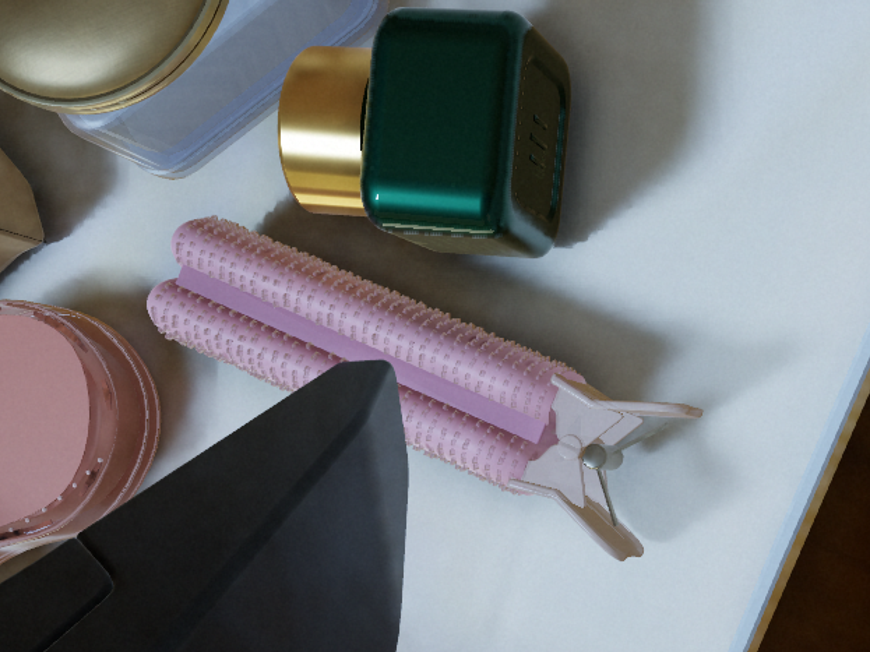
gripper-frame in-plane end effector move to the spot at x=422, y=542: 0.04 m left; 0.10 m down
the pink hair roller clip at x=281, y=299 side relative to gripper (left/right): Left
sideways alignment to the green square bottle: 0.02 m left
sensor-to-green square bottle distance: 0.24 m
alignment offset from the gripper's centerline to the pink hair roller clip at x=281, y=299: 0.06 m left; 0.05 m down
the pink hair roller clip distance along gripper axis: 0.14 m
